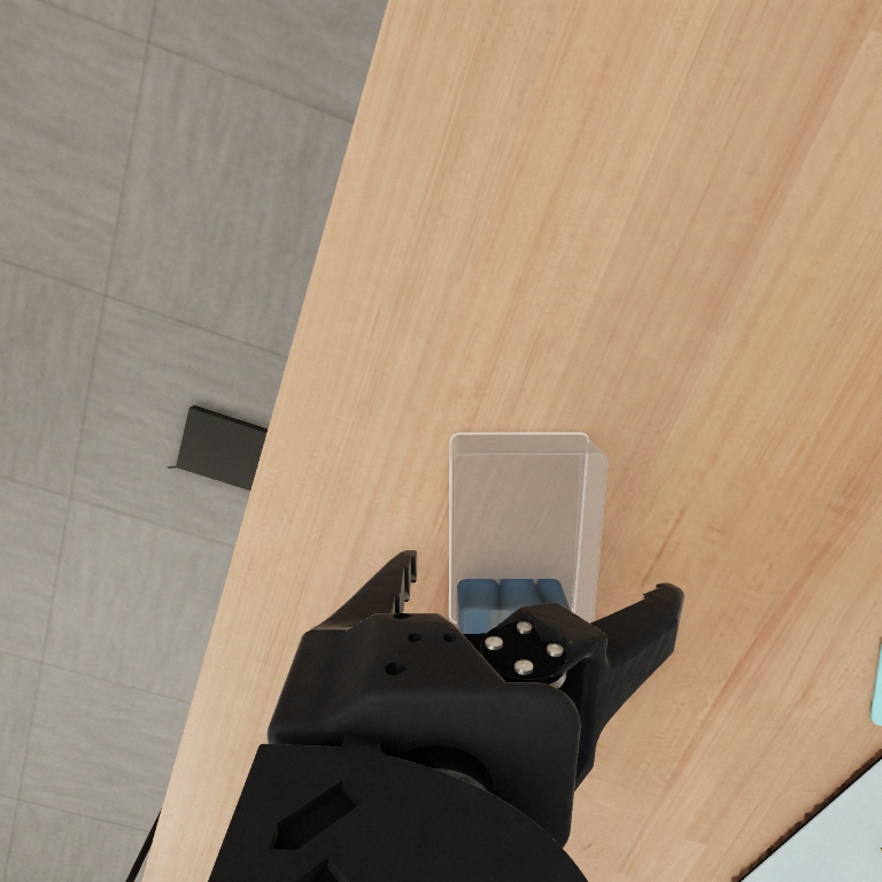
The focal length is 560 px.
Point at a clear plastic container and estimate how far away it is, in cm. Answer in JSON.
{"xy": [500, 493], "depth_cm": 22.7}
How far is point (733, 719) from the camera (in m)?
0.26
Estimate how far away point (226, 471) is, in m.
1.00
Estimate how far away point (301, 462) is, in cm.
22.4
